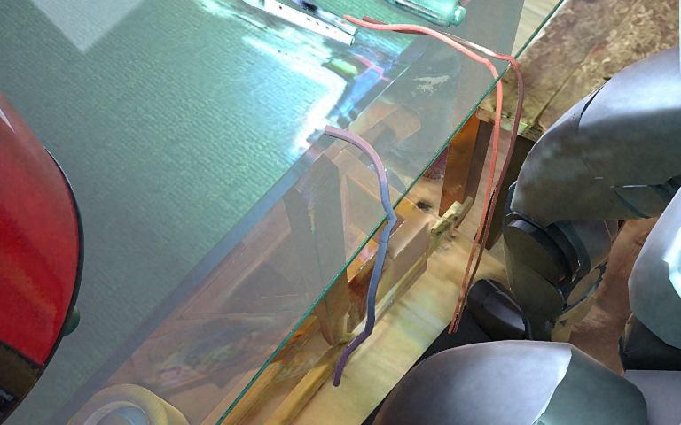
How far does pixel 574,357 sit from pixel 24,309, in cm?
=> 22.7 centimetres
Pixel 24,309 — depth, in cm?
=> 26.5 centimetres
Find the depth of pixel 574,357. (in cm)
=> 30.1 centimetres
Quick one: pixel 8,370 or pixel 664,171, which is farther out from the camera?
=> pixel 664,171
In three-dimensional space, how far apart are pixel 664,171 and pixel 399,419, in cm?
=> 21.9 centimetres
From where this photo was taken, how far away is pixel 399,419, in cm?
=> 38.5 centimetres
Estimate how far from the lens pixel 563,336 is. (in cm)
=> 86.8 centimetres
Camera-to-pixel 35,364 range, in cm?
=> 28.0 centimetres
